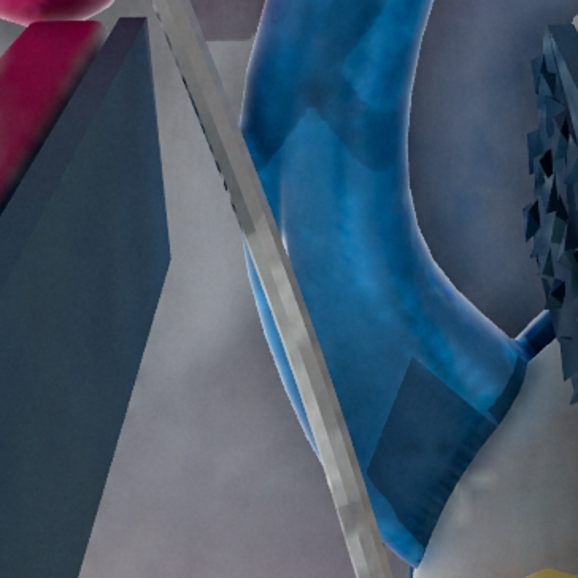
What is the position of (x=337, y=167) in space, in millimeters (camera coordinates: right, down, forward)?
(3, -9, 87)

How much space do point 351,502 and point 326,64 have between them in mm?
30

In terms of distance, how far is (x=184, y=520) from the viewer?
137 mm

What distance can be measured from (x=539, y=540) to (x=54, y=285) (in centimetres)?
4.0

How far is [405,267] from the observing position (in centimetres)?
9.2

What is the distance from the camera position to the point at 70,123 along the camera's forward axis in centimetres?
7.1

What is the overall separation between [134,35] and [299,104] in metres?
0.013

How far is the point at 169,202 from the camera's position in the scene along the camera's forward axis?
11.8cm

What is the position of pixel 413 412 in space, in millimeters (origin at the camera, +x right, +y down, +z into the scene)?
(10, 10, 96)

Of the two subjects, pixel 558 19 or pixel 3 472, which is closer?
pixel 3 472

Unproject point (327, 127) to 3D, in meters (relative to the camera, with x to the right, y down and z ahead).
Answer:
(0.003, -0.011, 0.086)

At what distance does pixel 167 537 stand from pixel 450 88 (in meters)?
0.060

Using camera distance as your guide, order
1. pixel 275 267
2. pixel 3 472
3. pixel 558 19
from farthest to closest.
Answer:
pixel 558 19 → pixel 275 267 → pixel 3 472

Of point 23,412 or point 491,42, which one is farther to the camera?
point 491,42

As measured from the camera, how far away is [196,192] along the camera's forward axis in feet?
0.386

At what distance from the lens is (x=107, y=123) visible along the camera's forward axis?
0.248ft

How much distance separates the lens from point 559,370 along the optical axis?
0.305 ft

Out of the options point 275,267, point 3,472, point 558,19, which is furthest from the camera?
point 558,19

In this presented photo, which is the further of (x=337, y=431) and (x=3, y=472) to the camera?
(x=337, y=431)

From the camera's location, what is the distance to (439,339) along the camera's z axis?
0.094 metres

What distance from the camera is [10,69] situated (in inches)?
3.19

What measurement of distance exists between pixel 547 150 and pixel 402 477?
0.096 feet

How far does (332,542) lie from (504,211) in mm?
44
